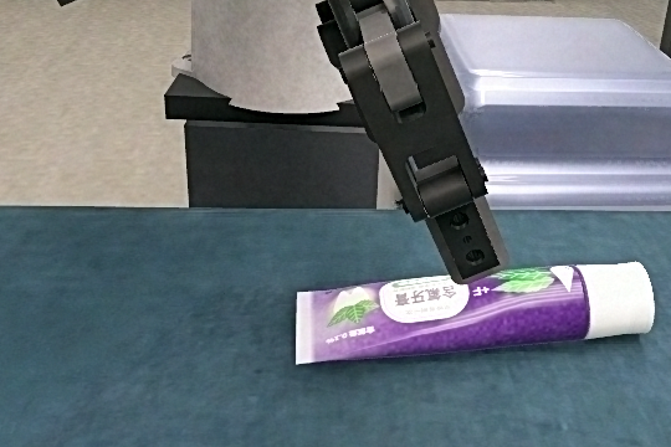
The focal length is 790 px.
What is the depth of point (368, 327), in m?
0.344
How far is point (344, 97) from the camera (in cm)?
57.6
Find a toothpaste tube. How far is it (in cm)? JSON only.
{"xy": [506, 322], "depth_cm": 34.9}
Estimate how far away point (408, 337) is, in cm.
34.2
